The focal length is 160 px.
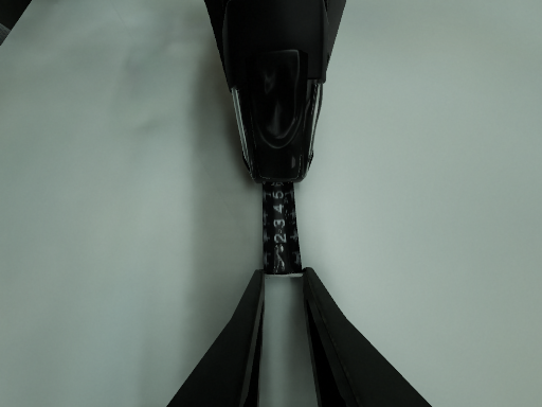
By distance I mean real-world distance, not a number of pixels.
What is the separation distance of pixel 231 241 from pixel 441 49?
272mm

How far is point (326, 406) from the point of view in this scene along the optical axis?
62 mm

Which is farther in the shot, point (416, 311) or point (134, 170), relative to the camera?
point (134, 170)

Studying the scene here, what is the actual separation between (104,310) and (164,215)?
6.5 centimetres

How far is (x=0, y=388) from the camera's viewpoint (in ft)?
0.30

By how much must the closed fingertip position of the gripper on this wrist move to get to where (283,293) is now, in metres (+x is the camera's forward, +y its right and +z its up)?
(0.005, 0.000, -0.014)

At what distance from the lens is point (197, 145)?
0.14 meters

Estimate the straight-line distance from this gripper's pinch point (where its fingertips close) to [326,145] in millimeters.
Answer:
103

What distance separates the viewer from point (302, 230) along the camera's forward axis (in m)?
0.11

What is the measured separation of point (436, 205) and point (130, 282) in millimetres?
211

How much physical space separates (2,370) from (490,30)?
0.47 meters

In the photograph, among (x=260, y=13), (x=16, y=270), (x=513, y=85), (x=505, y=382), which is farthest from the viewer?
(x=513, y=85)

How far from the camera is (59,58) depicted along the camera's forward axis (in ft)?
0.60

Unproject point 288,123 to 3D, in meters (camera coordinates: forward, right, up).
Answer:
(0.072, 0.008, 0.035)

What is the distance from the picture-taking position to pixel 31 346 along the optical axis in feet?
0.32

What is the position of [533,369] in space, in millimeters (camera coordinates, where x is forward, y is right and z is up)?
(85, 135, -86)

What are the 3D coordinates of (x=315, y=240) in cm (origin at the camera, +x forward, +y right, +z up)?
(11.0, 3.0, -2.4)

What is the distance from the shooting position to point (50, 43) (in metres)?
0.19

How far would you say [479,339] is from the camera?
0.09 m

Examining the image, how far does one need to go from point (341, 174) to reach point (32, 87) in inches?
12.54

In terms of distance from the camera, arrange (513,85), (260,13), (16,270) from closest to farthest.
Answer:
(260,13), (16,270), (513,85)

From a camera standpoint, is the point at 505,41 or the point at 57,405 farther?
the point at 505,41

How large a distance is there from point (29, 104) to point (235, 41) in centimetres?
25.0

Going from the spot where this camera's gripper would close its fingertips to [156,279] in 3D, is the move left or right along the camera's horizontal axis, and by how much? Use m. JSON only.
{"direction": "left", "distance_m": 0.081}

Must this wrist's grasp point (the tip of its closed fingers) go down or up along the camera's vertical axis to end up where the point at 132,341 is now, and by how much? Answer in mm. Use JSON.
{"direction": "down", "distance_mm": 39}

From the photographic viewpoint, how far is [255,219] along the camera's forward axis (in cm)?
11.6
